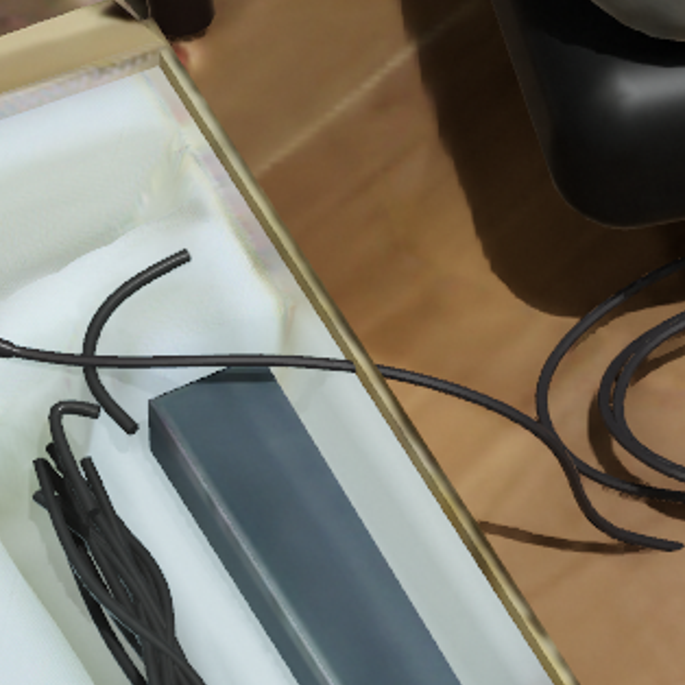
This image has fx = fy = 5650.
Query: Work out how far the dark blue-grey bar near <319, 581> is from the spot at pixel <470, 563>.
Result: approx. 4 cm
Query: How far does the bundled black cord near <101, 535> lie from the point of view of this shot?
Result: approx. 165 cm
Query: Calculate the distance from the coiled black cable near <633, 356> to the bundled black cord near <101, 535>.
Result: approx. 20 cm
Query: From this vantage point, how far off is the spot at pixel <73, 131>?
Result: approx. 172 cm
Query: How far does the dark blue-grey bar near <319, 581> lie from the point of view of this shot?
Result: approx. 162 cm
Query: Camera-to-coiled black cable near <633, 356> range?
Result: approx. 175 cm
Query: Estimate depth: the spot at pixel <22, 509>.
Result: approx. 167 cm
Query: i need the depth for the spot at pixel <563, 345>
Result: approx. 178 cm
